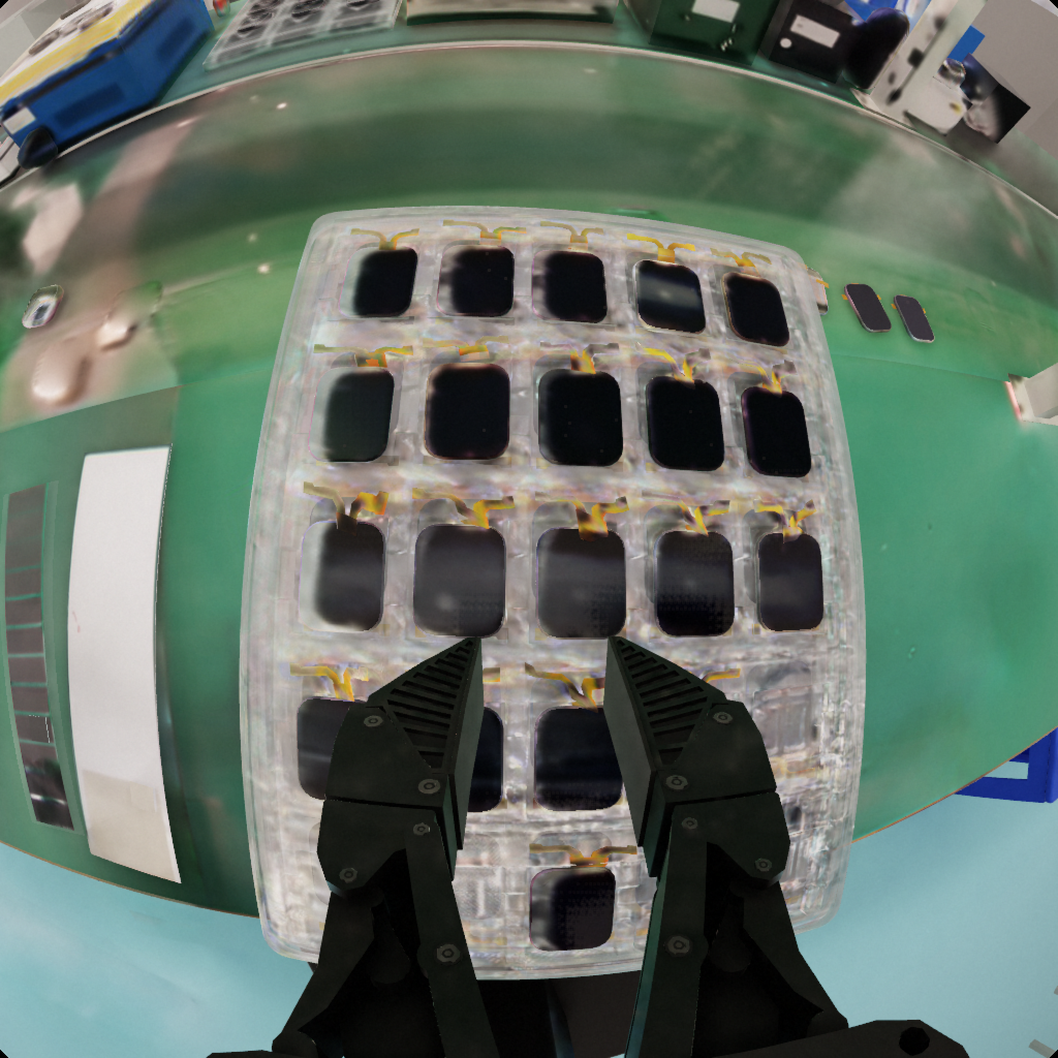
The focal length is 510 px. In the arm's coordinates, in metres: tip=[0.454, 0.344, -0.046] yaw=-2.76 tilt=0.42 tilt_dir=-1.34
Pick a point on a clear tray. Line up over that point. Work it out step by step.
Clear tray: at (814, 710)
Going straight down, the gripper lands at: (536, 665)
Offset right in the image ≈ 0.128 m
Offset up in the image ≈ -0.029 m
Image right, in the arm's axes = (cos(yaw), sin(yaw)) = (cos(-2.76), sin(-2.76)) = (-0.928, -0.372)
Image up, in the arm's axes = (-sin(yaw), cos(yaw)) = (0.372, -0.928)
Move = offset right * image right + offset up * image up = 0.128 * (-0.928, -0.372) + (-0.029) * (0.372, -0.928) = (-0.130, -0.021) m
New position = tip + move = (0.454, 0.344) + (-0.130, -0.021) = (0.324, 0.323) m
Distance to move = sqrt((-0.130)^2 + (-0.021)^2) = 0.132 m
Lined up before moving (within 0.02 m)? 0.132 >= 0.02, so no
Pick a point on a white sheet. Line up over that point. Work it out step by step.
White sheet: at (120, 674)
Going straight down, the gripper lands at: (536, 665)
Offset right in the image ≈ -0.246 m
Offset up in the image ≈ -0.026 m
Image right, in the arm's axes = (cos(yaw), sin(yaw)) = (cos(-2.76), sin(-2.76)) = (-0.928, -0.372)
Image up, in the arm's axes = (-sin(yaw), cos(yaw)) = (0.372, -0.928)
Move = offset right * image right + offset up * image up = -0.246 * (-0.928, -0.372) + (-0.026) * (0.372, -0.928) = (0.219, 0.116) m
New position = tip + move = (0.454, 0.344) + (0.219, 0.116) = (0.673, 0.460) m
Distance to move = sqrt(0.219^2 + 0.116^2) = 0.248 m
Lined up before moving (within 0.02 m)? 0.248 >= 0.02, so no
